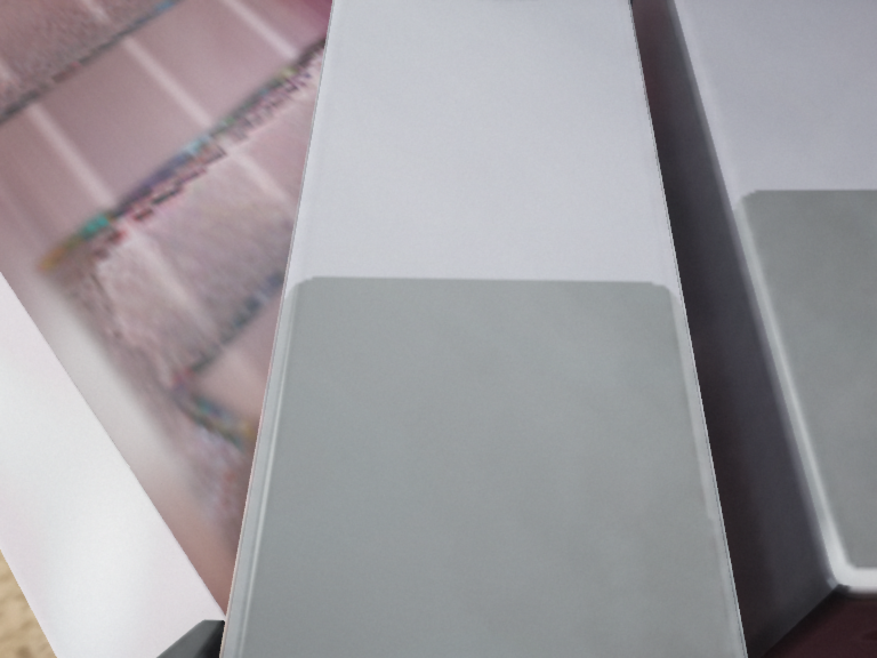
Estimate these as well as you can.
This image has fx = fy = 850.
<question>To aim at the surface at column 520, row 267, where should the TCP go, across and up or down, in m? A rough figure will do.</question>
<answer>0.01 metres to the right / 0.05 metres up</answer>
<question>How long is a straight line from the fingertips to the surface at column 609, row 9, in m? A rough figure will do.</question>
<answer>Roughly 0.10 metres</answer>
<question>How far ahead along the tool axis is the surface at column 344, row 142 from the TCP, in m? A rough figure will do.</question>
<answer>Roughly 0.04 metres</answer>
<question>In this wrist-cam shot, is the surface at column 344, row 142 on the left or the right side of the fingers?</question>
<answer>Left</answer>
<question>Quick one: in the hand's frame, is the surface at column 344, row 142 up or down from the tool line, and how far, in m? A rough figure will do.</question>
<answer>0.06 metres up</answer>
